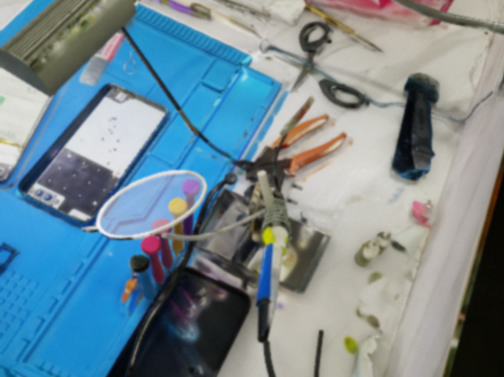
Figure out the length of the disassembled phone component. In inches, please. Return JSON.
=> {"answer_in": 6.1}
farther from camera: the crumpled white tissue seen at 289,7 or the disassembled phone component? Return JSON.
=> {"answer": "crumpled white tissue"}
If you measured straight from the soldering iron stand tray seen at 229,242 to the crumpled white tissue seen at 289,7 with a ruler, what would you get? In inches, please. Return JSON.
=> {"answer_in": 12.5}
